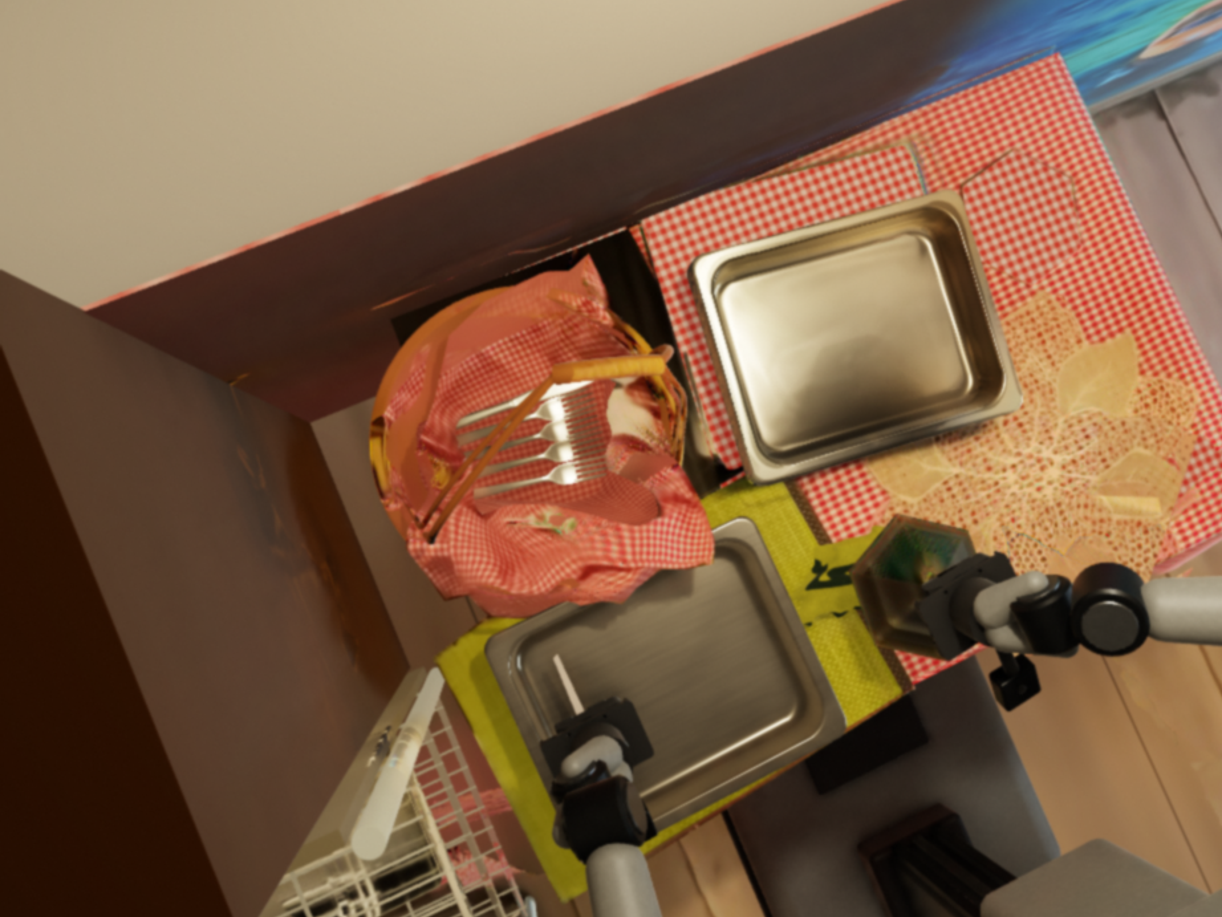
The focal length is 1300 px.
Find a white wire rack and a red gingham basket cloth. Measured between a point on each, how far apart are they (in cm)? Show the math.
White wire rack: pixel (392, 871), depth ≈ 152.9 cm
Red gingham basket cloth: pixel (636, 510), depth ≈ 139.2 cm
Offset in the image plane ≈ 52.9 cm
Depth offset = 152.9 - 139.2 = 13.7 cm
Straight-line distance = sqrt(offset in the image plane^2 + depth offset^2) = sqrt(52.9^2 + 13.7^2) = 54.6 cm
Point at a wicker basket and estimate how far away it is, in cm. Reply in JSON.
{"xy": [396, 458], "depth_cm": 139.7}
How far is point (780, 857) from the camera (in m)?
2.032
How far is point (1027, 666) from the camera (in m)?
1.247
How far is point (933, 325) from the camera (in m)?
1.523
